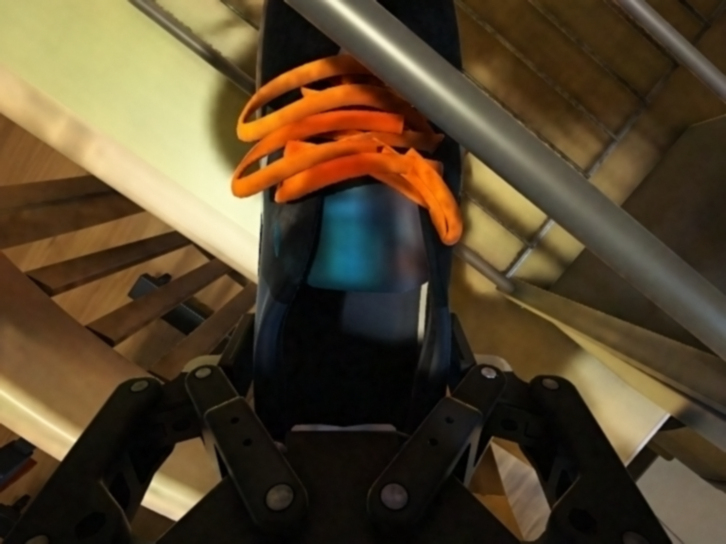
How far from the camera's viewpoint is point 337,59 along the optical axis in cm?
14.0

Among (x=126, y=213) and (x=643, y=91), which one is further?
(x=126, y=213)

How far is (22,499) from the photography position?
1107 millimetres

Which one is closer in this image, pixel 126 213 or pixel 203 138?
pixel 203 138

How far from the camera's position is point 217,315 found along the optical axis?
379 mm

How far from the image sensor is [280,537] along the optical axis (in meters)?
0.081

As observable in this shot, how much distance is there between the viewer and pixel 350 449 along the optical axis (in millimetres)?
103

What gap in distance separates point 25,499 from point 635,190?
1.617m

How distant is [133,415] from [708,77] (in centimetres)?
15.8

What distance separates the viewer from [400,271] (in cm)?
13.4

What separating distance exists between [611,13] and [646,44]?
0.116 ft

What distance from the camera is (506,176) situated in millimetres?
75

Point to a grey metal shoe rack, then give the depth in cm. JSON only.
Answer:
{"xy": [472, 113], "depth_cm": 7.0}

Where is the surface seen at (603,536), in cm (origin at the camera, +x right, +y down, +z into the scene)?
(5.0, 5.5, 8.0)

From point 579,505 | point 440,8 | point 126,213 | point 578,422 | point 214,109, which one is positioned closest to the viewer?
point 579,505

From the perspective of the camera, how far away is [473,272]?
30.6 cm

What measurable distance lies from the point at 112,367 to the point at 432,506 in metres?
0.239

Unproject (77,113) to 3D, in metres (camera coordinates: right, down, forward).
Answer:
(-0.208, -0.116, 0.279)
